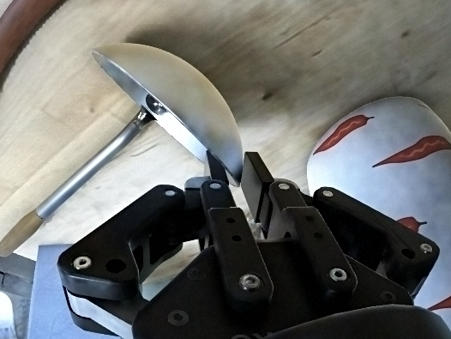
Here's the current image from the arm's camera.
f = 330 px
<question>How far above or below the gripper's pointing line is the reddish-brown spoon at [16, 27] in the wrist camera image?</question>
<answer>79 mm up</answer>
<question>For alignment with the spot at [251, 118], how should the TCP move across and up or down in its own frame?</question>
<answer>25 mm to the right, 10 mm up</answer>
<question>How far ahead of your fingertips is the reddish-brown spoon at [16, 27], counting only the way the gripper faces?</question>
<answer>8 mm</answer>
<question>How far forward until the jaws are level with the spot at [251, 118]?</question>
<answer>57 mm</answer>
